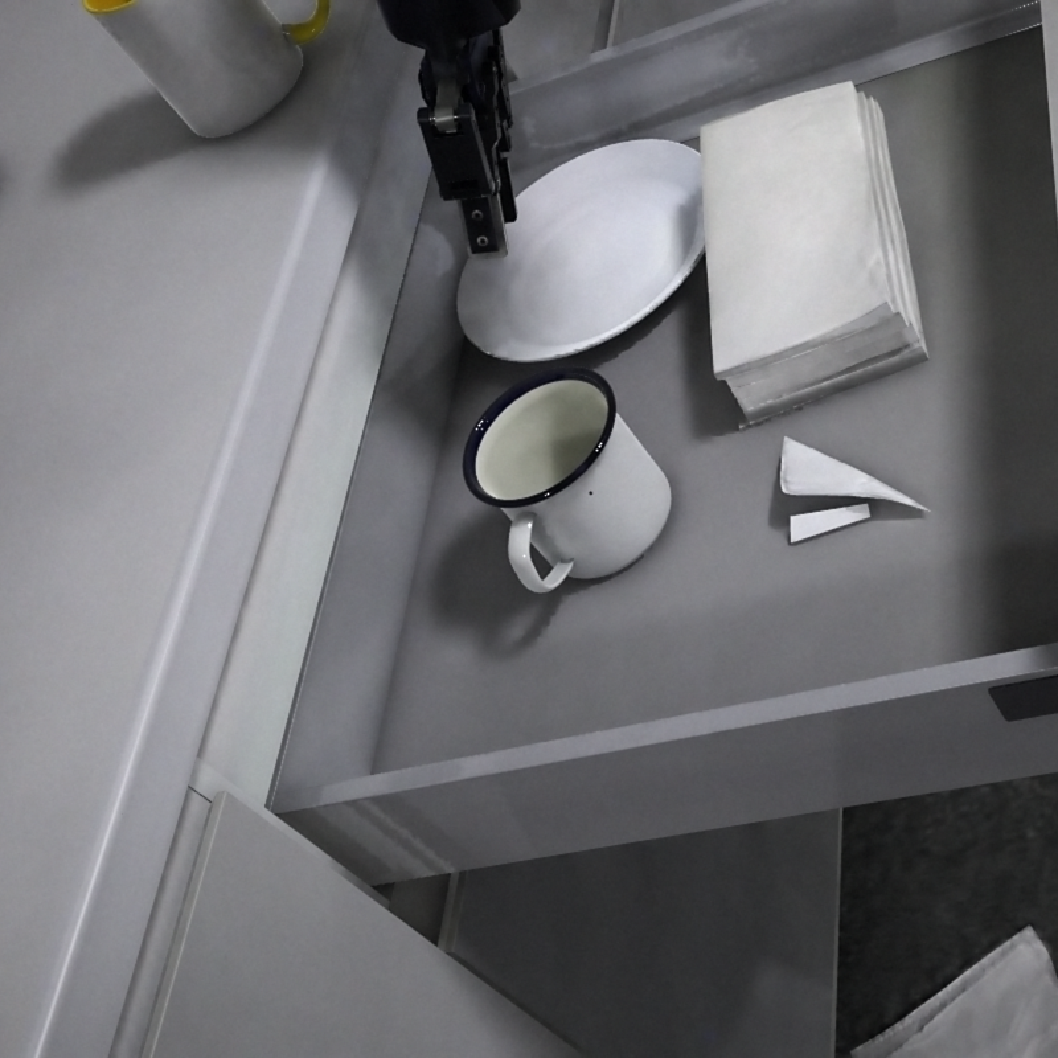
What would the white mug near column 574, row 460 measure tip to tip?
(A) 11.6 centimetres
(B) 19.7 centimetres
A
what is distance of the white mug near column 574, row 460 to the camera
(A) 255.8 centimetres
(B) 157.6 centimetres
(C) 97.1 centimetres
C
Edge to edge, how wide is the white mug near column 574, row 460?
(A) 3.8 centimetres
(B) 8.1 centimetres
B
